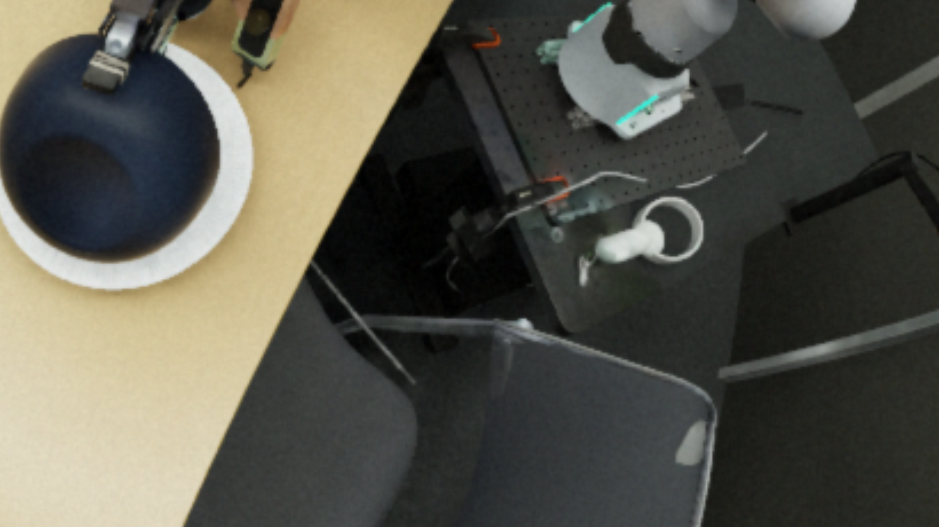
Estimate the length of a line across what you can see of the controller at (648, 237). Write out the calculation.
Physical span ≈ 7.7 cm
Opposite edges: (648, 204), (648, 260)
Span in pixels = 260 − 204 = 56 px
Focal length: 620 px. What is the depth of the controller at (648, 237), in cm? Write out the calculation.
Depth = focal length × physical span ÷ span in pixels = 620 × 7.7 ÷ 56 = 85.2 cm
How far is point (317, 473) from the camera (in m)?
0.662
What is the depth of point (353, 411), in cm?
70.9
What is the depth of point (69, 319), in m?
0.410
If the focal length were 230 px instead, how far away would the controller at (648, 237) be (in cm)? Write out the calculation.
Depth = focal length × physical span ÷ span in pixels = 230 × 7.7 ÷ 56 = 31.6 cm
